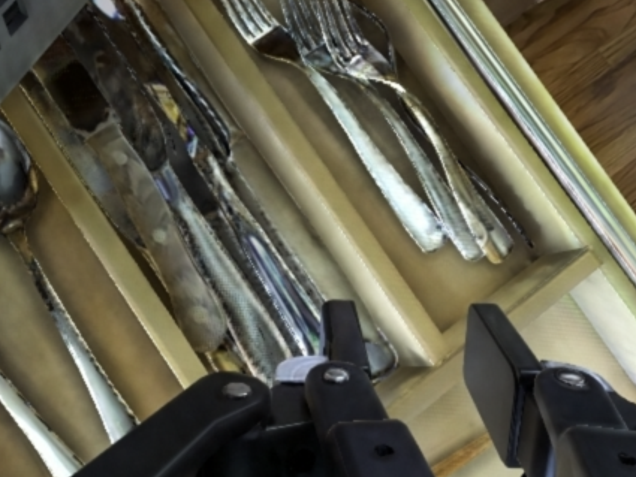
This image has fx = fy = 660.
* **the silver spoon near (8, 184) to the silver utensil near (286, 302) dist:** 0.13 metres
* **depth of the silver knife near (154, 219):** 0.29 metres
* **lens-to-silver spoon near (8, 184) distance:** 0.29 metres
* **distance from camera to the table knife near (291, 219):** 0.31 metres
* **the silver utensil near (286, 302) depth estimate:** 0.30 metres
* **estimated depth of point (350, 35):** 0.35 metres
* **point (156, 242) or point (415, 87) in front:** point (156, 242)
